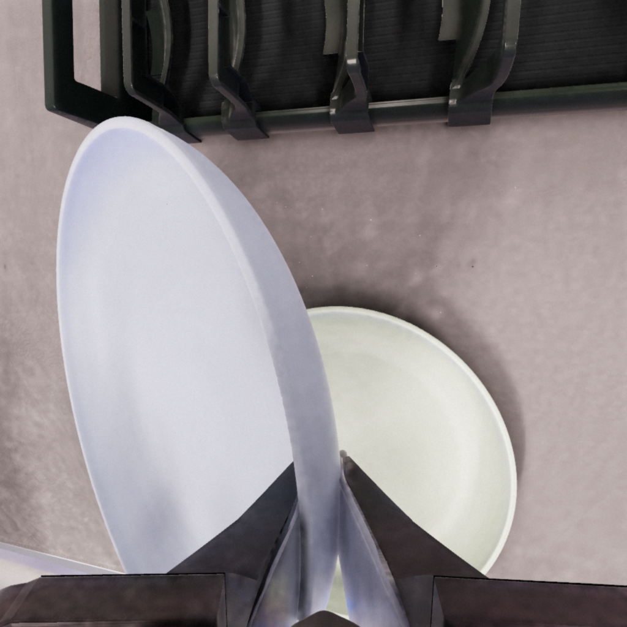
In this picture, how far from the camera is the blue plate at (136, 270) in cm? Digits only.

21.2

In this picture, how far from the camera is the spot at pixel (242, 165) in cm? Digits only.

30.6

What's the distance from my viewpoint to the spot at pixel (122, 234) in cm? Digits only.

20.9

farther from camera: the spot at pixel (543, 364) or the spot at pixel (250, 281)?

spot at pixel (543, 364)

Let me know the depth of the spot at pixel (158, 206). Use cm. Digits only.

18.2

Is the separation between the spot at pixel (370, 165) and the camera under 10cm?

No.

